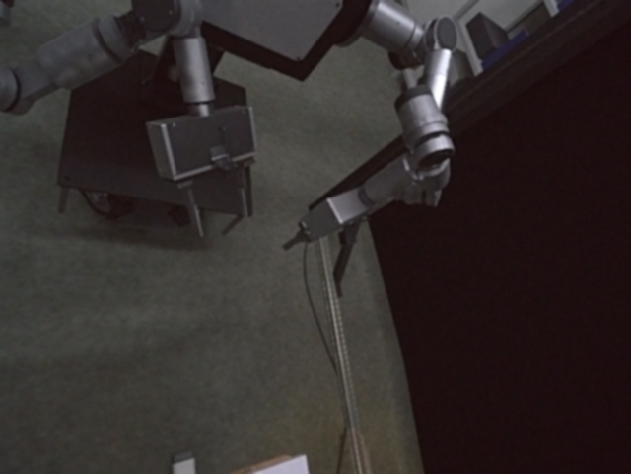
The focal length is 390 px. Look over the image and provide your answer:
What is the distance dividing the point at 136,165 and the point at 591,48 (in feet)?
4.010

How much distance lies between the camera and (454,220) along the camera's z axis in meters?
1.365

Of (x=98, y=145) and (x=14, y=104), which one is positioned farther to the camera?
(x=98, y=145)

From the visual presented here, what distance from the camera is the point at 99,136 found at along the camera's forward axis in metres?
0.992

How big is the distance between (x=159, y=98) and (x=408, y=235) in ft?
3.323

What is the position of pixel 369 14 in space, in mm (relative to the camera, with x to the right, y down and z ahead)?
(95, -394, 684)

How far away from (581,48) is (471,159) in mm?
429

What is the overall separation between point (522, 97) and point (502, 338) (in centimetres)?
73.1

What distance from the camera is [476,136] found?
128.1cm

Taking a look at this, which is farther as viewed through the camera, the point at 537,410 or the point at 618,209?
the point at 537,410

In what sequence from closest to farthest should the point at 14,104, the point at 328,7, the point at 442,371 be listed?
the point at 14,104
the point at 328,7
the point at 442,371

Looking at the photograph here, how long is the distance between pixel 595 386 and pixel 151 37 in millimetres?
1214

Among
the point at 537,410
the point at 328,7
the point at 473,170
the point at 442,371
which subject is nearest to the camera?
the point at 328,7

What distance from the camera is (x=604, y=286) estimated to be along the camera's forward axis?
0.965 m

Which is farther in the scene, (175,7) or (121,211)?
(121,211)

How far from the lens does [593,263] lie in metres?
0.982

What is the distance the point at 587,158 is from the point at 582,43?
28.1 centimetres

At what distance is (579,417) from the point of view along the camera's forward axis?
3.270 ft

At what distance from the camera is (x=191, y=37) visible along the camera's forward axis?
0.529m

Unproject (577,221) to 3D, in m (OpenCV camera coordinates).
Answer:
(0.687, -0.040, 1.014)

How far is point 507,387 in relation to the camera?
1.172 meters

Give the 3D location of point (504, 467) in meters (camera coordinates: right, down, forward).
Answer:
(0.568, 0.692, 1.162)

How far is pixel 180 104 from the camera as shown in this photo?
1.155m
